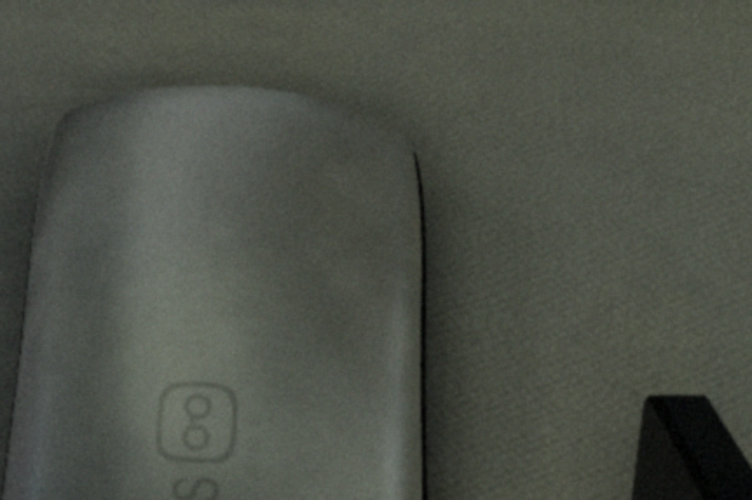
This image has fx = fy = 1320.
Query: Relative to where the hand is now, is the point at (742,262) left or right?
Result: Right.
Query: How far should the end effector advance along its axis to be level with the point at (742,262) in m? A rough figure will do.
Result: 0.06 m.
